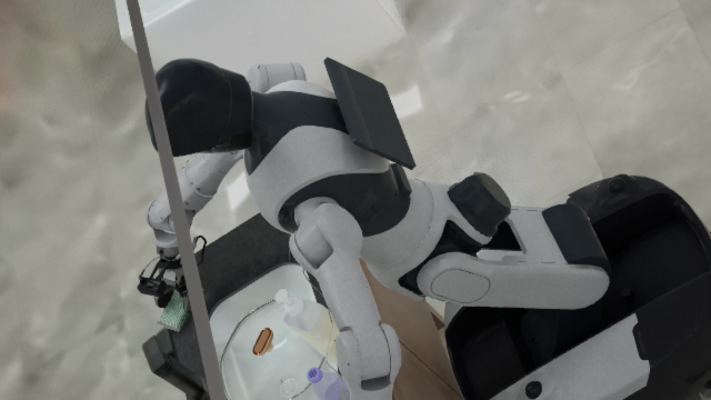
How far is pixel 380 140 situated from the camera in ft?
11.744

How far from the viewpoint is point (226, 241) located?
4394mm

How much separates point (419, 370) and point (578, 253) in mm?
535

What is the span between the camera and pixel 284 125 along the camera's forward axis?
3544mm

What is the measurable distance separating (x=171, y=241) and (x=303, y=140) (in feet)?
2.675

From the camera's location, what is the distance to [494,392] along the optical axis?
4398mm

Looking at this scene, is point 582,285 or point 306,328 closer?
point 306,328

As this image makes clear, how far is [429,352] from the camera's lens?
4494mm

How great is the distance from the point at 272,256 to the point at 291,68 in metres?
0.627

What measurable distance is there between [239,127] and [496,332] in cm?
126.2

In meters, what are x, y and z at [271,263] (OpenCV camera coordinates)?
(-0.208, 0.159, 4.274)

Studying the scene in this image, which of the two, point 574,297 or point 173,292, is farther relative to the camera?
point 173,292

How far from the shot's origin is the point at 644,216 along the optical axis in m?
4.345

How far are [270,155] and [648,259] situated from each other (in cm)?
123.9

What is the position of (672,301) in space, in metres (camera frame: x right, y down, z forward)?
(0.758, 0.243, 4.110)

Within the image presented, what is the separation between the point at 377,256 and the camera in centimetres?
382.3

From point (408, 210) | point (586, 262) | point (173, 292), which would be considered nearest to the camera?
point (408, 210)

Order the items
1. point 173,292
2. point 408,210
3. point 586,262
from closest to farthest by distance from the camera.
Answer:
point 408,210 → point 586,262 → point 173,292

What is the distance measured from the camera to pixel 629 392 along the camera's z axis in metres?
4.108

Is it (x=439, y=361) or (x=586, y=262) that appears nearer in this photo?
(x=586, y=262)

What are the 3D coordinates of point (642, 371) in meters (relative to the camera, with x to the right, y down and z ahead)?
(0.682, 0.408, 4.085)

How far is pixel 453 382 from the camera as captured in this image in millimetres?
4550

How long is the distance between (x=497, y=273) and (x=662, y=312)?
44.9 cm
